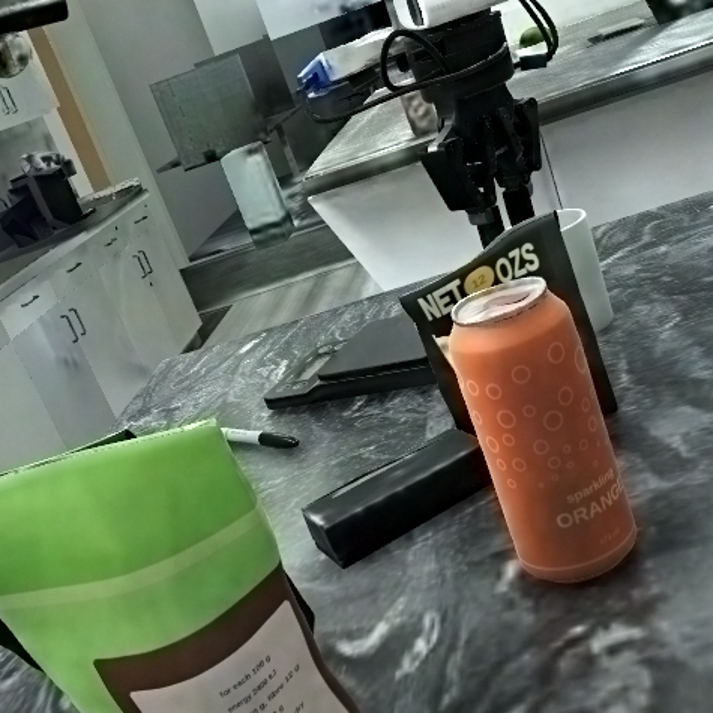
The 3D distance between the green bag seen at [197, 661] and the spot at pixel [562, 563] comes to 0.22 metres.
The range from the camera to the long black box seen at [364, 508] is 0.67 metres.
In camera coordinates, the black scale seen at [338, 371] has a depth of 0.95 metres.
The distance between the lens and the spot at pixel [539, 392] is 0.52 metres.
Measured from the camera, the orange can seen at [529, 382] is 0.51 metres away.
